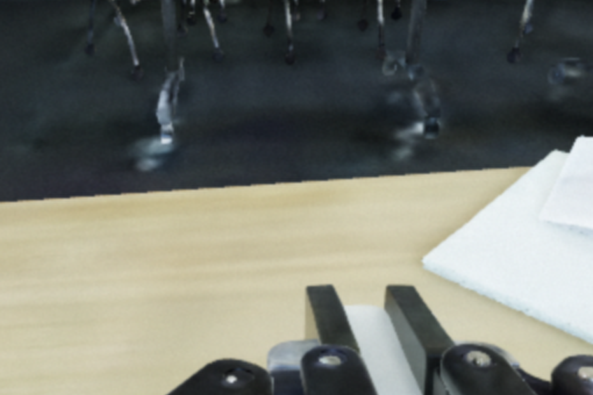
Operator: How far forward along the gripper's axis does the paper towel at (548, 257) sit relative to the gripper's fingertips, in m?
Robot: 0.209 m forward.
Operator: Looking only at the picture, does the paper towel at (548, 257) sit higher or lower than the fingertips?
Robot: In the picture, the paper towel at (548, 257) appears higher than the fingertips.
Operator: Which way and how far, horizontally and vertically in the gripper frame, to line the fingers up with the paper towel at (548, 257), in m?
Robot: Shift 0.158 m to the right and 0.057 m down.
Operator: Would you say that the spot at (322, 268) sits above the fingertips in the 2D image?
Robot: Yes.
